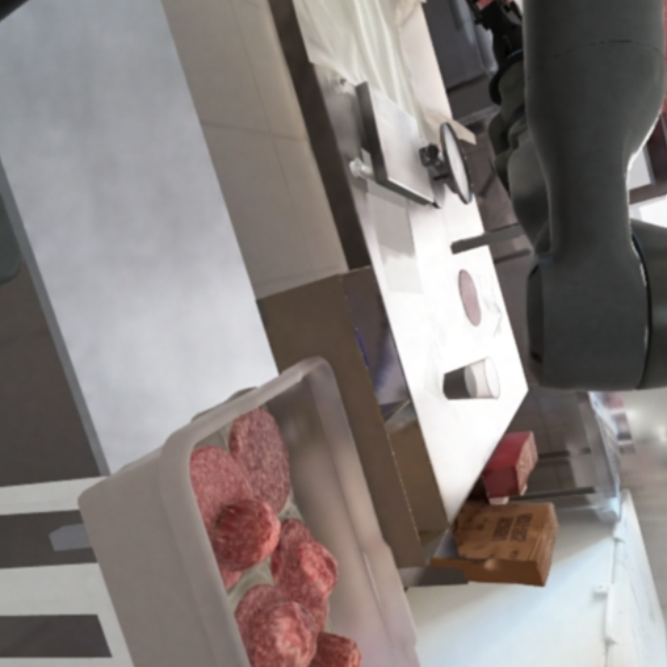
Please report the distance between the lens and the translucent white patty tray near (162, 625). around 509 mm
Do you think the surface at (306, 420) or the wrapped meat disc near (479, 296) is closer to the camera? the surface at (306, 420)
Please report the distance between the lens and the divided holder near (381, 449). around 807 mm
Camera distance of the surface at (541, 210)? around 484 mm
